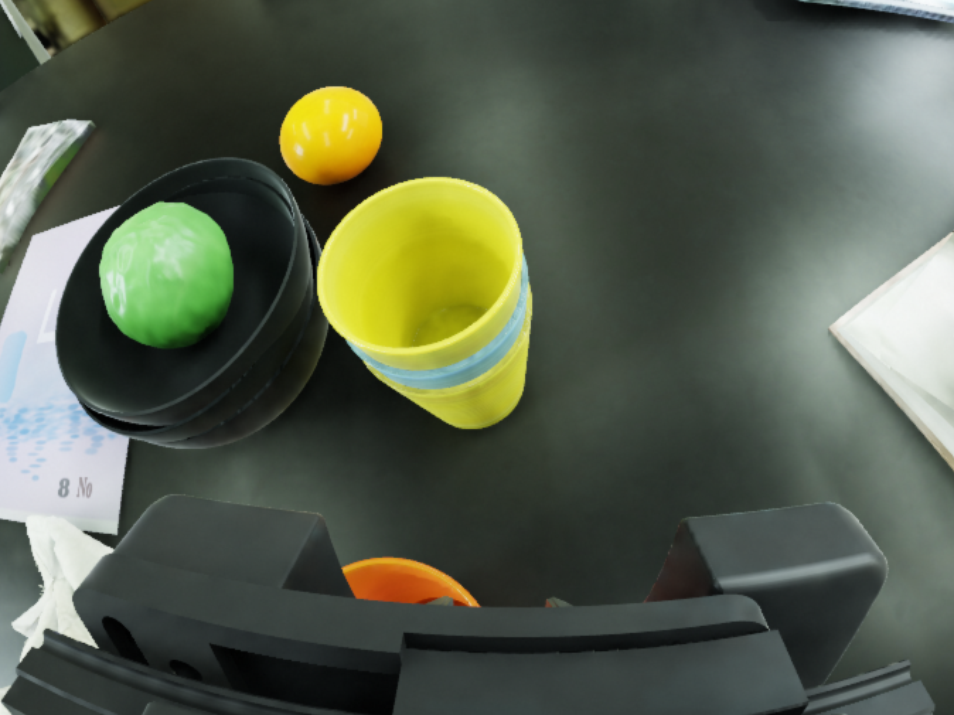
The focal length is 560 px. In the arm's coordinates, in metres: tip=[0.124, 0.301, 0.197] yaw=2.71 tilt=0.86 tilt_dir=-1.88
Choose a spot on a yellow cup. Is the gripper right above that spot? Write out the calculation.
Yellow cup: pixel (479, 411)
Where the gripper would land: (532, 605)
Gap right in the picture: about -0.021 m
Gap up in the picture: about 0.087 m
Picture right, in the arm's axes = (cos(yaw), sin(yaw)) = (cos(2.71), sin(2.71)) = (-0.908, 0.418)
Picture up, in the arm's axes = (-sin(yaw), cos(yaw)) = (-0.418, -0.908)
Move = gap right * picture right + gap up * picture up = -0.021 * (-0.908, 0.418) + 0.087 * (-0.418, -0.908) = (-0.017, -0.088) m
Goal = tip + move = (0.124, 0.301) + (-0.017, -0.088) = (0.107, 0.213) m
Length of the move = sqrt((-0.017)^2 + (-0.088)^2) = 0.090 m
Lined up (within 0.02 m)? 0.090 >= 0.02, so no
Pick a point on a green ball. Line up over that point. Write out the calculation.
Green ball: pixel (167, 265)
Where the gripper would land: (532, 605)
Gap right in the picture: about -0.170 m
Gap up in the picture: about 0.139 m
Picture right, in the arm's axes = (cos(yaw), sin(yaw)) = (cos(2.71), sin(2.71)) = (-0.908, 0.418)
Picture up, in the arm's axes = (-sin(yaw), cos(yaw)) = (-0.418, -0.908)
Move = gap right * picture right + gap up * picture up = -0.170 * (-0.908, 0.418) + 0.139 * (-0.418, -0.908) = (0.096, -0.197) m
Goal = tip + move = (0.124, 0.301) + (0.096, -0.197) = (0.220, 0.104) m
Length of the move = sqrt(0.096^2 + (-0.197)^2) = 0.219 m
Already lined up (within 0.02 m)? 0.219 >= 0.02, so no
